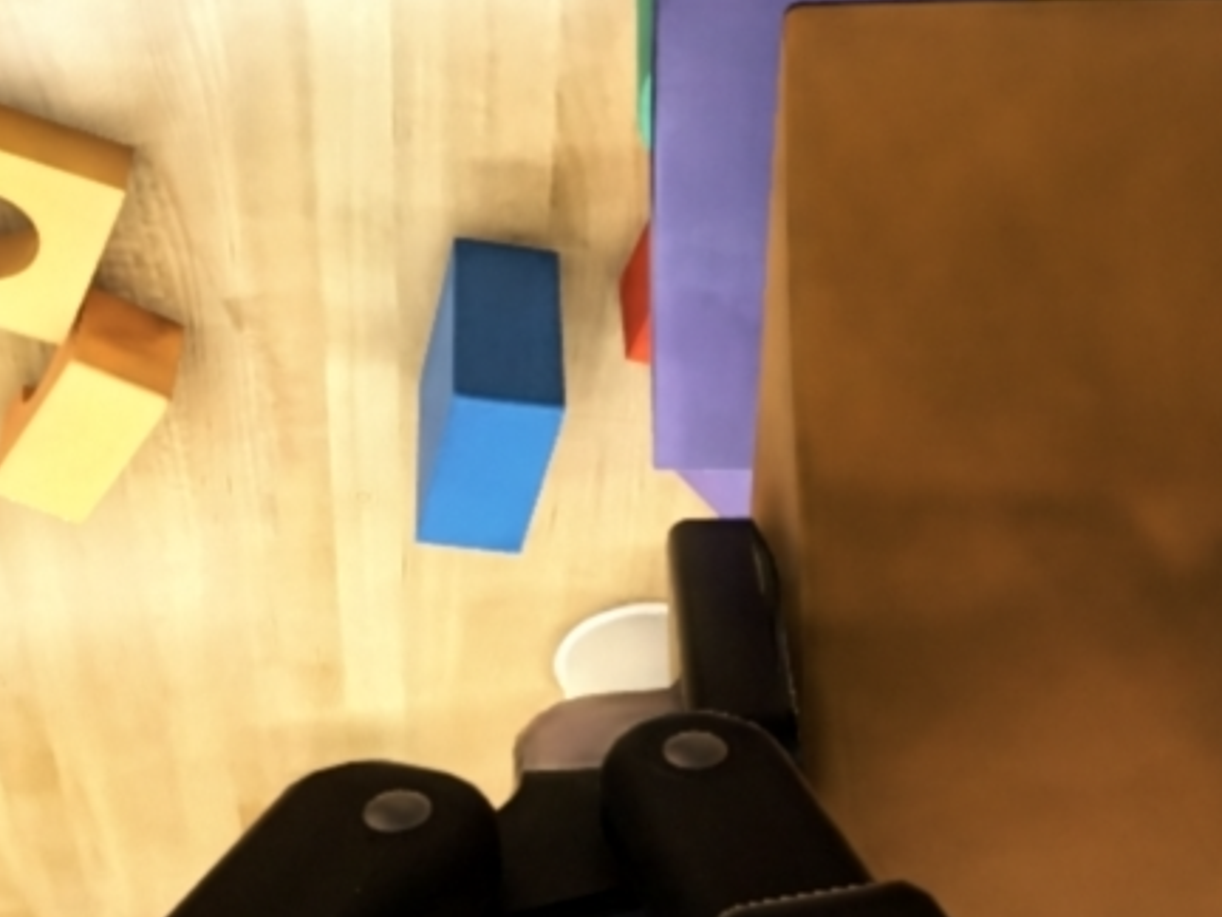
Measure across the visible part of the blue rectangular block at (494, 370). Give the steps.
True size ≈ 10.5 cm
Edge pixels: (474, 548), (510, 243)
Size in pixels = √((510 - 474)² + (548 - 243)²) = 307 px
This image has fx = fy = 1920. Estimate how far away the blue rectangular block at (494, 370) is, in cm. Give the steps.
Depth = focal length · true size / size in pixels = 1920 · 10.5 / 307 = 65.7 cm
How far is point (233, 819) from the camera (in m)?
0.905
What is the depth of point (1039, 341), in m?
0.137
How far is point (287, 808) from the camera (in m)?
0.113
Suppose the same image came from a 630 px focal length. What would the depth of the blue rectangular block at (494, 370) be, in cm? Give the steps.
Depth = focal length · true size / size in pixels = 630 · 10.5 / 307 = 21.5 cm
